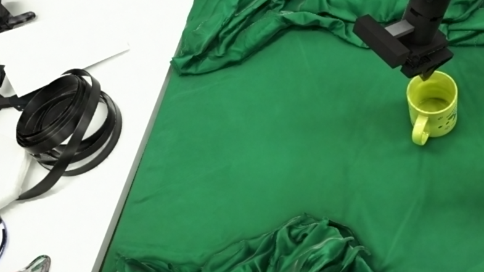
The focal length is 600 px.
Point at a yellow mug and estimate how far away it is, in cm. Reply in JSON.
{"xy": [435, 94], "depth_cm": 111.6}
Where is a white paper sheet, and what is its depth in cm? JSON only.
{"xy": [55, 50], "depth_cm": 142.2}
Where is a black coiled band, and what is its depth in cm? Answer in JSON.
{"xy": [73, 116], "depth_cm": 122.4}
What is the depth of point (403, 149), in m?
1.098
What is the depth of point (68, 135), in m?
1.225
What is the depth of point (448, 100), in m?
1.108
